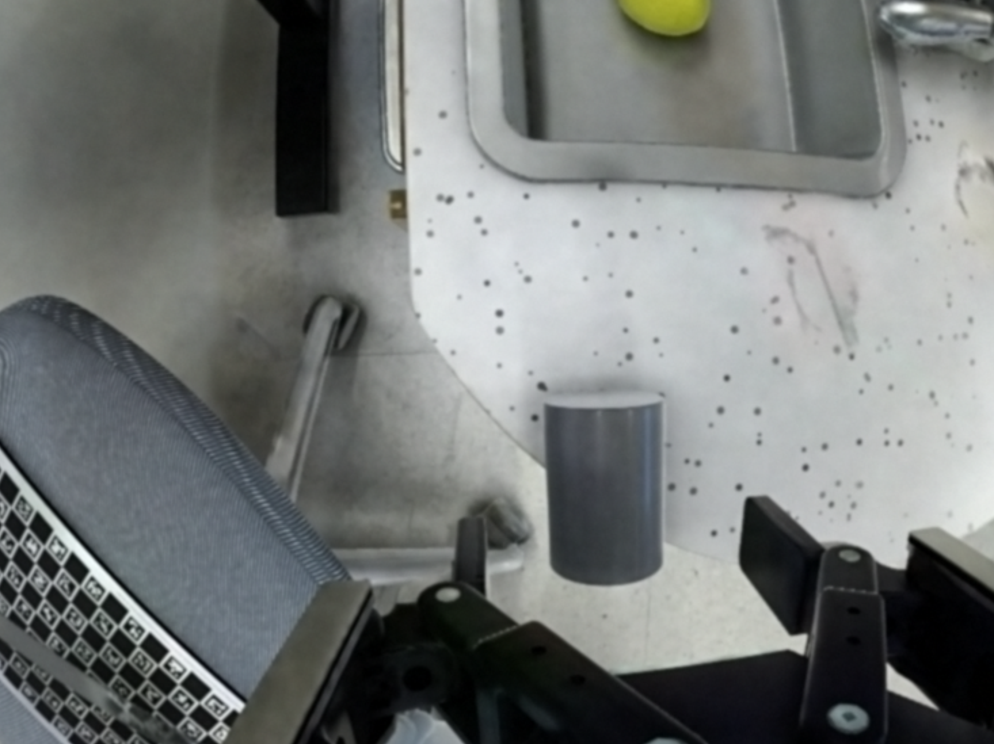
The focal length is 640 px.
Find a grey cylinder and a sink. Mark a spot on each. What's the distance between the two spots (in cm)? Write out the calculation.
Grey cylinder: at (606, 432), depth: about 20.1 cm
Sink: at (548, 99), depth: about 27.5 cm
Difference in the image plane: about 16.3 cm
Depth difference = 27.5 - 20.1 = 7.4 cm
Total distance = sqrt(difference in the image plane^2 + depth difference^2) = sqrt(16.3^2 + 7.4^2) = 17.9 cm
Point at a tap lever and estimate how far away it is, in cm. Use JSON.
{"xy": [917, 11], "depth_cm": 17.0}
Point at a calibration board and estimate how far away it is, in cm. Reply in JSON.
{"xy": [63, 601], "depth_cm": 38.5}
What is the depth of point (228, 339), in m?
0.800
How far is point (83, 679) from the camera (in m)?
0.399
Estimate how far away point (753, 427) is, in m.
0.244
